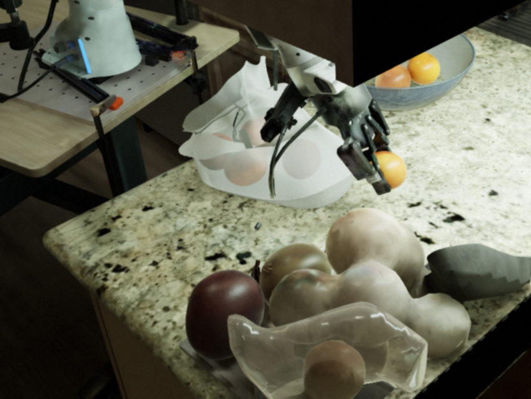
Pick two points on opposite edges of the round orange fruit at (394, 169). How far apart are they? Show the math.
Physical size ≈ 5.3 cm
Opposite edges: (386, 151), (401, 184)
Apparent size = √((401 − 386)² + (184 − 151)²) = 36 px
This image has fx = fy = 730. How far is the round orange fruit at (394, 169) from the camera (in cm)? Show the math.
Depth = focal length × physical size / apparent size = 730 × 5.3 / 36 = 107.5 cm
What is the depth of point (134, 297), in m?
0.991
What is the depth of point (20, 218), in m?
2.657
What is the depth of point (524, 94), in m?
1.397
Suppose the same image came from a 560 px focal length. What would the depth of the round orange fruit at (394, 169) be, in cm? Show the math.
Depth = focal length × physical size / apparent size = 560 × 5.3 / 36 = 82.4 cm
